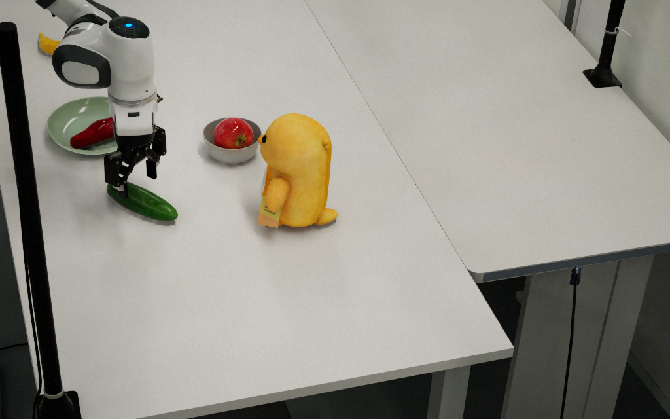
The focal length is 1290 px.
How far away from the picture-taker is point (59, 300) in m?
2.275

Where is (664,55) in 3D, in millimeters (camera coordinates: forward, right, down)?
(2847, 726, -339)

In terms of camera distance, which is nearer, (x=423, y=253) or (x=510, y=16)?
(x=423, y=253)

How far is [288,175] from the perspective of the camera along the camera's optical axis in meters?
2.377

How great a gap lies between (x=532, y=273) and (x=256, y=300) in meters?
0.533

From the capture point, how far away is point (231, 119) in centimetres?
260.8

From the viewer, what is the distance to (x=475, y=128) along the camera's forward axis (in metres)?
2.786

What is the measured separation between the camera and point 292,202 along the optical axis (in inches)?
94.66

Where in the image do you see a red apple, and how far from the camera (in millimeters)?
(241,134), 2598 millimeters

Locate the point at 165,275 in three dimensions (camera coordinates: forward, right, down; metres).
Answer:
(2.342, -0.306, 0.120)

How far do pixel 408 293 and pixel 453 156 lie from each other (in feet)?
1.512

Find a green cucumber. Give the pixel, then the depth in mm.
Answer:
(154, 208), 2448 mm

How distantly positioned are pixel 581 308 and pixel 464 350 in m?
0.499

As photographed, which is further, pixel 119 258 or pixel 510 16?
pixel 510 16

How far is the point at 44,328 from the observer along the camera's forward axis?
193.6 cm

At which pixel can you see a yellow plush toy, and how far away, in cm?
(303, 166), 235.6 cm

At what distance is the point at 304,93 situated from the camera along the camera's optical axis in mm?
2858

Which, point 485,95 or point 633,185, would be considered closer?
point 633,185

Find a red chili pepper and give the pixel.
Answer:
(93, 135)

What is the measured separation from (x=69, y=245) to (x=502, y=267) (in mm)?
807

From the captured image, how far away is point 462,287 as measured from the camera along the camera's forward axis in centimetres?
235.7
